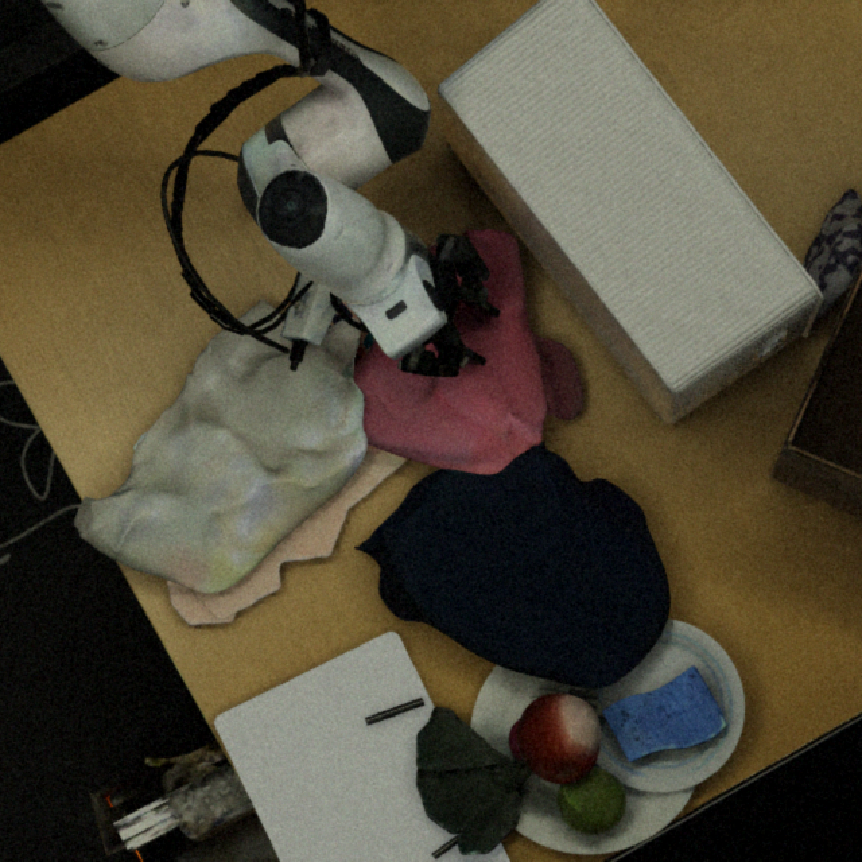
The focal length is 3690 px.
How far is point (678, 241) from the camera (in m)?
3.344
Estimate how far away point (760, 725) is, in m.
3.558
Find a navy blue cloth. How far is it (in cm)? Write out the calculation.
Location: (443, 565)
Edges: (409, 490), (654, 644)
Size in pixels = sqrt((654 - 409)^2 + (644 - 490)^2) = 289 px
Actual size: about 28.3 cm
Depth = focal length * actual size / size in pixels = 3690 * 28.3 / 289 = 361.3 cm
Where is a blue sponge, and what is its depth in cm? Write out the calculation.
Location: (635, 723)
Edges: (618, 742), (713, 697)
Size in pixels = sqrt((713 - 618)^2 + (742 - 697)^2) = 105 px
Actual size: about 10.1 cm
Depth = focal length * actual size / size in pixels = 3690 * 10.1 / 105 = 354.9 cm
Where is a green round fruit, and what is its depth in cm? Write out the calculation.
Location: (593, 816)
Edges: (561, 819), (623, 787)
Size in pixels = sqrt((623 - 561)^2 + (819 - 787)^2) = 70 px
Actual size: about 6.6 cm
Depth = focal length * actual size / size in pixels = 3690 * 6.6 / 70 = 347.9 cm
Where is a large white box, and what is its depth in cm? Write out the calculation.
Location: (668, 321)
Edges: (495, 37), (751, 368)
Size in pixels = sqrt((751 - 495)^2 + (368 - 37)^2) = 418 px
Actual size: about 39.2 cm
Depth = focal length * actual size / size in pixels = 3690 * 39.2 / 418 = 346.0 cm
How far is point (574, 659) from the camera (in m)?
3.510
